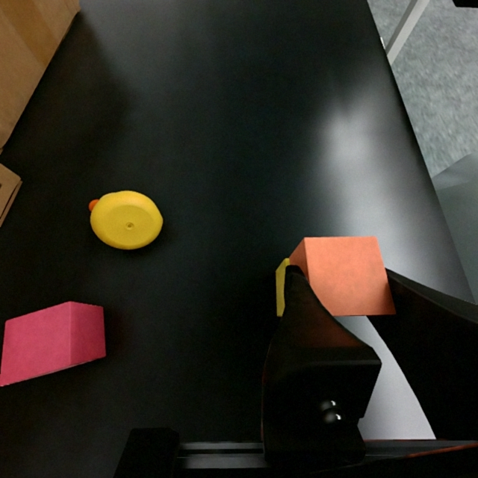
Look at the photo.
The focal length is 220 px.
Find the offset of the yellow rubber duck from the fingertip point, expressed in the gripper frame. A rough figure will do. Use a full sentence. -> In the end effector's own frame, reaching the yellow rubber duck takes a move of 12 cm left, 1 cm up and 5 cm forward.
